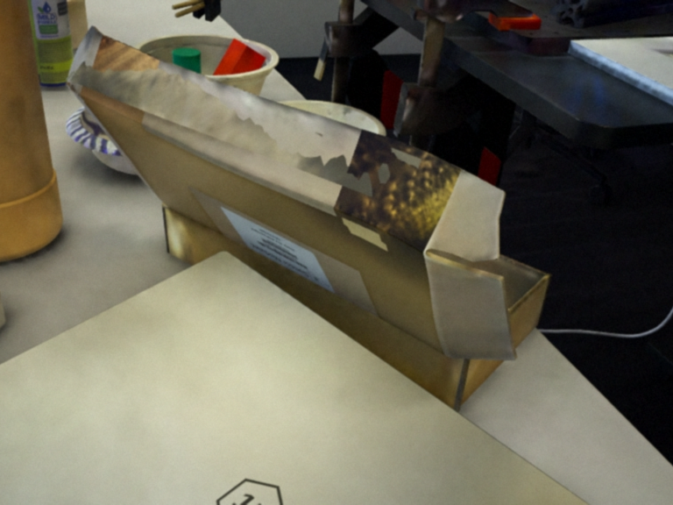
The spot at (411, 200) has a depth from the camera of 33.3 centimetres.
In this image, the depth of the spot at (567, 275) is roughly 198.6 centimetres.
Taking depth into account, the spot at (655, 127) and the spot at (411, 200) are 23.3 centimetres apart.
